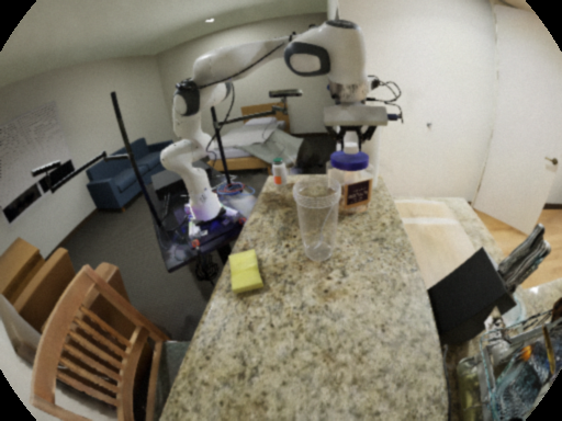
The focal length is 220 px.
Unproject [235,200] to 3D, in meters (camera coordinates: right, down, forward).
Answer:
(-0.268, -0.061, 1.287)

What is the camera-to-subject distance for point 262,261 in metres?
0.55

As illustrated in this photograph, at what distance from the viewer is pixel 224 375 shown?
313 mm

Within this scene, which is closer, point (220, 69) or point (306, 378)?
point (306, 378)

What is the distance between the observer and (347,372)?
297 mm

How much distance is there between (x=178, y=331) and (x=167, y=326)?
0.378 feet

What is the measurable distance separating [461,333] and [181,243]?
111.9 centimetres

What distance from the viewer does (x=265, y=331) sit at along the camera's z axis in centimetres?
38.8

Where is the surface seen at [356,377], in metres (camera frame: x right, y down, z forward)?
(0.126, 0.282, 0.285)

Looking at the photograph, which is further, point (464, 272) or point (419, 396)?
point (464, 272)

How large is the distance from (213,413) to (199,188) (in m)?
0.86

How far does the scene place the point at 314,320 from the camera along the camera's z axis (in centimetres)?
39.6

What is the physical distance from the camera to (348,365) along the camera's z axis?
0.31 meters

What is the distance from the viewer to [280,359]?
336mm

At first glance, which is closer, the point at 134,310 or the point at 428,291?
the point at 428,291

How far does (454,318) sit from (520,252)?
7.52 inches

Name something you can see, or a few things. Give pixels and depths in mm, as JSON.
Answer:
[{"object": "yellow sponge", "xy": [240, 262], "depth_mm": 530}, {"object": "wooden chair", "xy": [172, 359], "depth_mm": 610}, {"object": "clear tall plastic cup", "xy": [315, 228], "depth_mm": 458}, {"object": "dish rack", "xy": [497, 332], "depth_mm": 250}]

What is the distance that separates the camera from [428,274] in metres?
0.52
